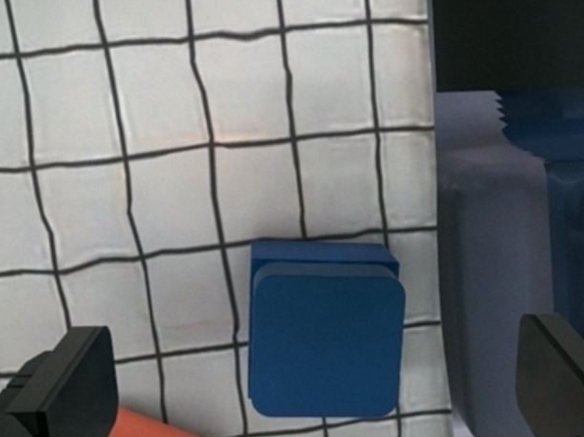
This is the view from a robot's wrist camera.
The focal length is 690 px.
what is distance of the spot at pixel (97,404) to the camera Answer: Roughly 134 mm.
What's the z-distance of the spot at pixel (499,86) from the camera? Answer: Roughly 482 mm.
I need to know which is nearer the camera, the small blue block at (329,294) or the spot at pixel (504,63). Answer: The small blue block at (329,294) is closest.
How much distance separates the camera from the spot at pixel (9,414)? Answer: The spot at pixel (9,414) sits about 105 mm away.
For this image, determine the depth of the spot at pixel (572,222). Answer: Maybe 485 mm.
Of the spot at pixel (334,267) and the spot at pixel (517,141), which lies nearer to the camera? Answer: The nearer one is the spot at pixel (334,267).
